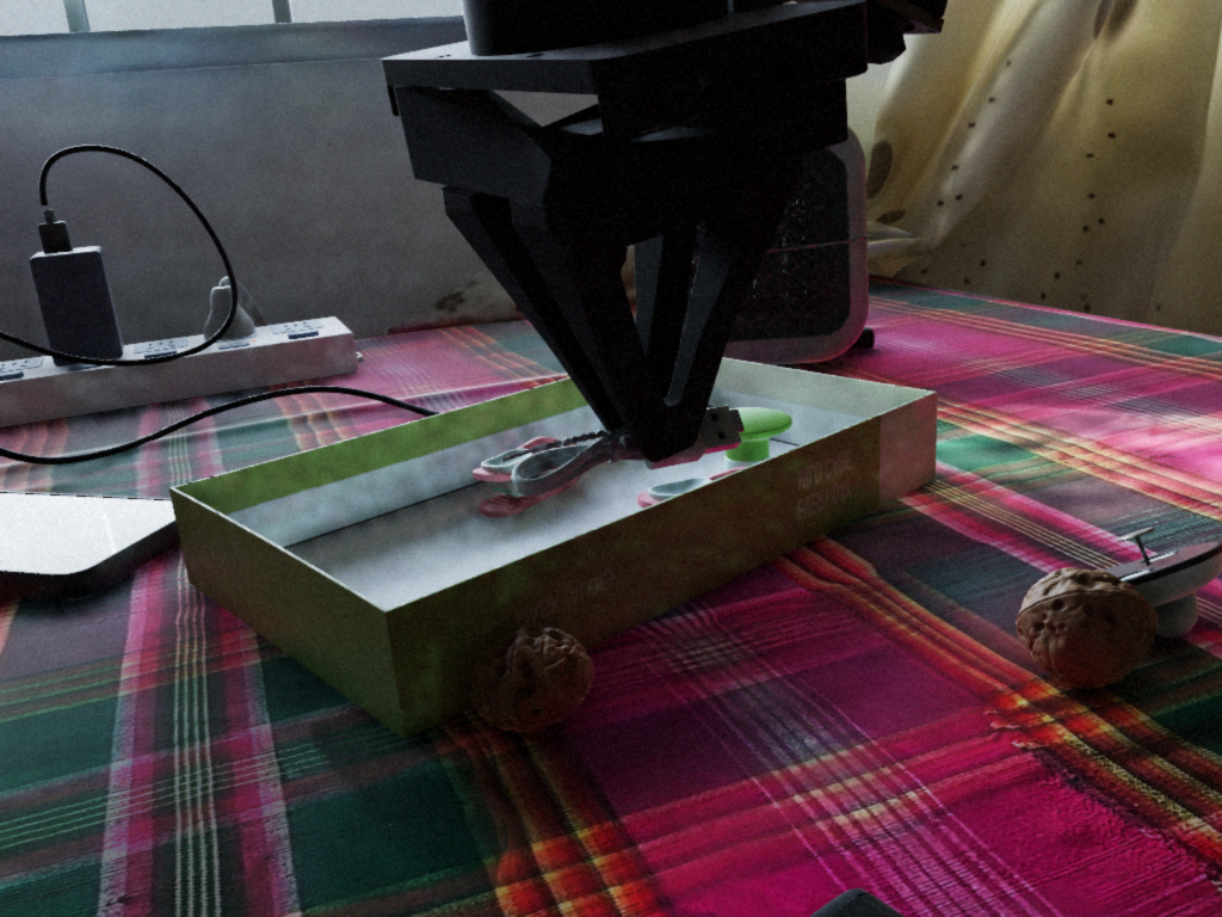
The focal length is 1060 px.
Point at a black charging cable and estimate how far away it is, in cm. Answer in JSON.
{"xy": [113, 363], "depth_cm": 62.8}
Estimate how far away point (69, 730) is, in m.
0.29
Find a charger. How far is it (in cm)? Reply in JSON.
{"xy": [61, 290], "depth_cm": 63.5}
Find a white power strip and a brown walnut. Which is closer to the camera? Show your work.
White power strip: pixel (238, 368), depth ≈ 66.6 cm
Brown walnut: pixel (530, 689), depth ≈ 26.5 cm
Comparison: 26.5 < 66.6
Closer: brown walnut
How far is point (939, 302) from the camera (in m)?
0.78
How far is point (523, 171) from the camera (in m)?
0.22
